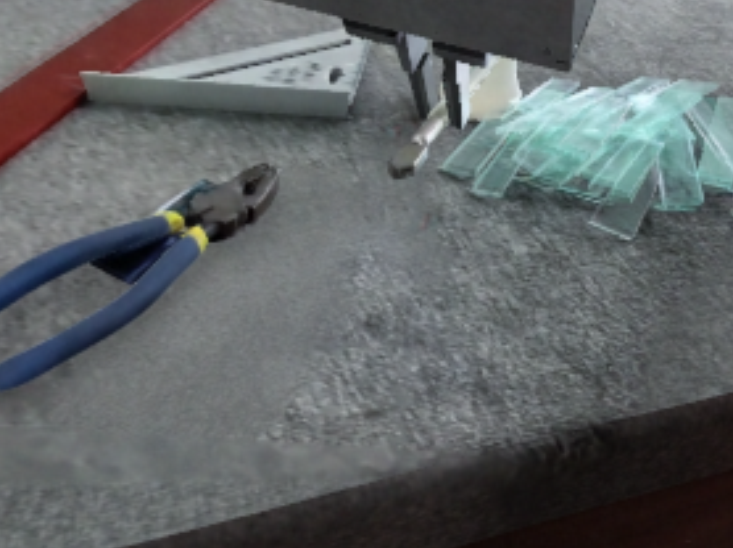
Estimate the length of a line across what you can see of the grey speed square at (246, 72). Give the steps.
Physical span ~ 18.9 cm
Opposite edges: (79, 72), (360, 72)
Span in pixels = 360 - 79 = 281 px
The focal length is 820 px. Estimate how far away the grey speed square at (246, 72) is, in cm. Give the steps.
Distance = focal length * physical span / span in pixels = 820 * 18.9 / 281 = 55.2 cm
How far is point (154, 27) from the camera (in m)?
0.66
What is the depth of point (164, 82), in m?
0.56
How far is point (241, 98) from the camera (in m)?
0.56
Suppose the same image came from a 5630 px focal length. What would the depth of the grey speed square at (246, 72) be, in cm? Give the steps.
Distance = focal length * physical span / span in pixels = 5630 * 18.9 / 281 = 378.7 cm
